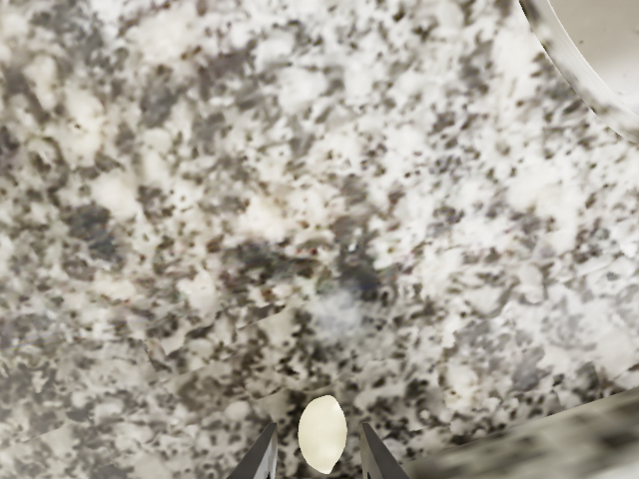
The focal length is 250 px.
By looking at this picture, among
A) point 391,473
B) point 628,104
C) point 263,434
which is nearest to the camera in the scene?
point 391,473

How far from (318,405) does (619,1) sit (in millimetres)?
359

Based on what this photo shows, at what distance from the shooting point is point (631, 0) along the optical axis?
195 mm

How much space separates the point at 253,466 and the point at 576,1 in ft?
1.18

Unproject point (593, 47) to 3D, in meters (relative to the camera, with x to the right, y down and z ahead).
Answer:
(0.218, -0.153, 0.198)

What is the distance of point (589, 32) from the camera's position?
197 mm

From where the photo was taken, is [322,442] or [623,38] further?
[623,38]

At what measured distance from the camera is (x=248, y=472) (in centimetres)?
7.1

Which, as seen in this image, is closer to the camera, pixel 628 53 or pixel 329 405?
pixel 329 405

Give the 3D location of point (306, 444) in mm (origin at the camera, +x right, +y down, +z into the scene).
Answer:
(-5, 76, 92)

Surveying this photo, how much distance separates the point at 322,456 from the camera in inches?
3.54

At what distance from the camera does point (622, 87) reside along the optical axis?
0.20 m

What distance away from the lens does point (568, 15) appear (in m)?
0.20

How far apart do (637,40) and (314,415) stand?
1.154 feet

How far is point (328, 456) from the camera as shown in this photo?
0.09 m

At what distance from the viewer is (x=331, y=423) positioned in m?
0.09
